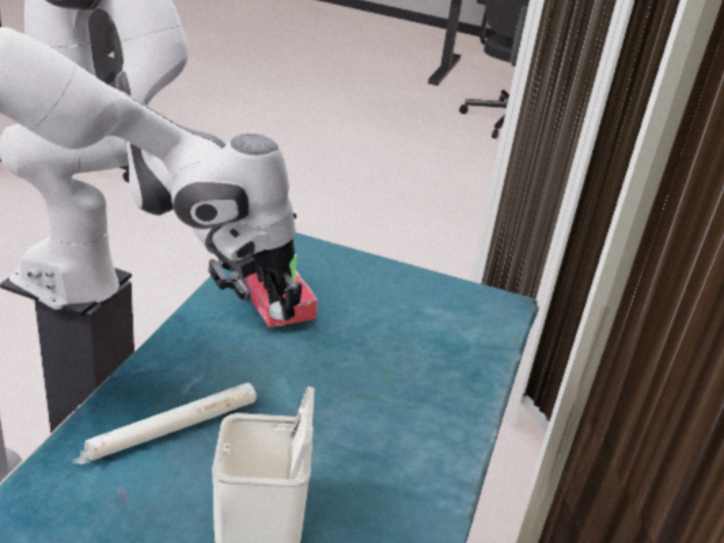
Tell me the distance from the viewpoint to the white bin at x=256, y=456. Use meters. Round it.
roughly 1.3 meters
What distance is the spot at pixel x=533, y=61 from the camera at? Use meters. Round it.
roughly 2.5 meters
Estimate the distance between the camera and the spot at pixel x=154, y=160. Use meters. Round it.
roughly 1.5 meters
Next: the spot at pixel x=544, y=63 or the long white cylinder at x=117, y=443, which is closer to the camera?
the long white cylinder at x=117, y=443
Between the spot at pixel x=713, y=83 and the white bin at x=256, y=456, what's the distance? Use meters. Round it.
roughly 0.9 meters
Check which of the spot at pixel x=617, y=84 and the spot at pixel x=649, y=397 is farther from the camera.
the spot at pixel x=617, y=84
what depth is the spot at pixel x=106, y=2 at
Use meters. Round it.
roughly 1.4 meters
